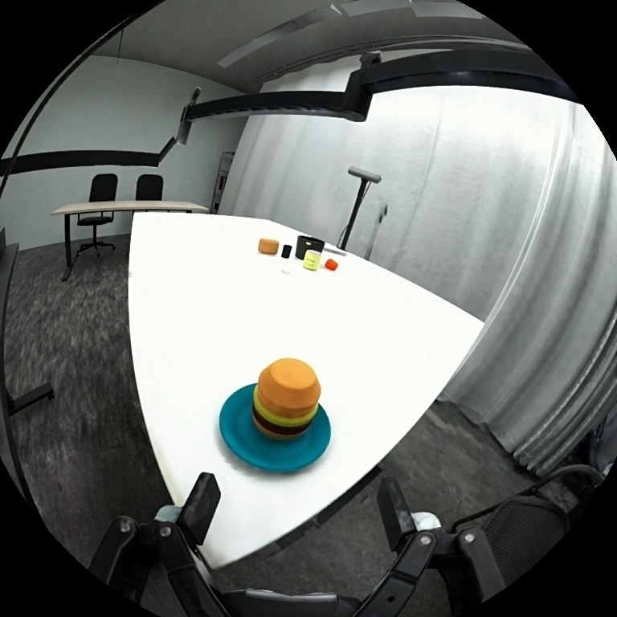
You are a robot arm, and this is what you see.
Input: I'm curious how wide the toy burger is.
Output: Roughly 0.052 m.
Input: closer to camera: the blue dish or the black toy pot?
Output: The blue dish.
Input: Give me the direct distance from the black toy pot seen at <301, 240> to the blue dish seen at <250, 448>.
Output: Roughly 0.647 m.
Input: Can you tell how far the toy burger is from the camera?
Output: Roughly 0.156 m.
